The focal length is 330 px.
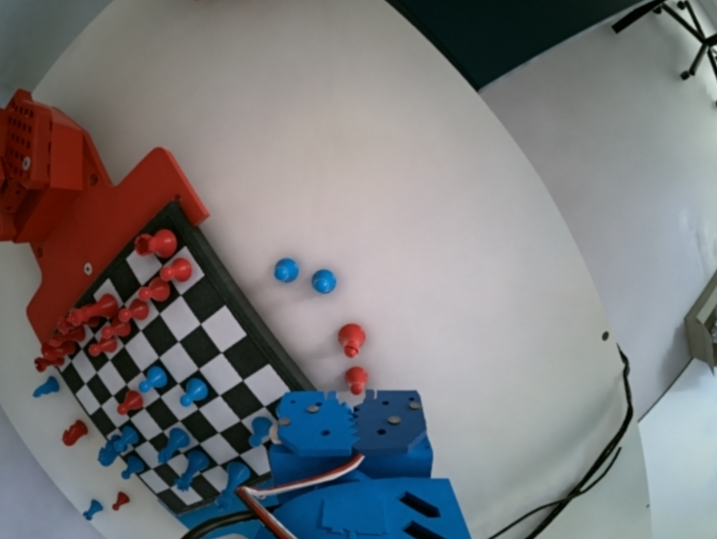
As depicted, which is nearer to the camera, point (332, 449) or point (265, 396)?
point (332, 449)

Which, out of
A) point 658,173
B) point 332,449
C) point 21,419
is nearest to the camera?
point 332,449

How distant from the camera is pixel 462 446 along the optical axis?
0.709 ft

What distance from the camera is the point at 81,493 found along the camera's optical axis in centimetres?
22.5

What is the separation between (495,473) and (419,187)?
227 millimetres

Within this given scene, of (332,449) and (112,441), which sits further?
(112,441)

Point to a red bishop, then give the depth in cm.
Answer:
(349, 339), 19.0 cm

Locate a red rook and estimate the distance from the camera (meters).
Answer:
[169,244], 0.175 meters

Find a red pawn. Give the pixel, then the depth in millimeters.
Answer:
(354, 374), 201 millimeters

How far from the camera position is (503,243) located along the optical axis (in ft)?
0.656

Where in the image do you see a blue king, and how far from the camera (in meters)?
[235,473], 0.189 meters

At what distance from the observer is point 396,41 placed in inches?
7.27

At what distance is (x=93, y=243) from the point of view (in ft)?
0.614

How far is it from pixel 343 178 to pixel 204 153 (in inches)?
3.65

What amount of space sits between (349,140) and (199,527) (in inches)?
7.86

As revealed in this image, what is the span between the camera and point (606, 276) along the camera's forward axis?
95.1 cm

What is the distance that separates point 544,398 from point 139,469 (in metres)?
0.324

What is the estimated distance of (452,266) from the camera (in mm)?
201

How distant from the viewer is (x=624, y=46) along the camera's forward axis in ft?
2.787

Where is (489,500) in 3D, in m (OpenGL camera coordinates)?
(0.114, -0.196, -0.224)

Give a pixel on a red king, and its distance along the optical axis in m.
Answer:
(102, 307), 0.172 m

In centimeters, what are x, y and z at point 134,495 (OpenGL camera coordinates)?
(-21.8, -22.1, -22.3)
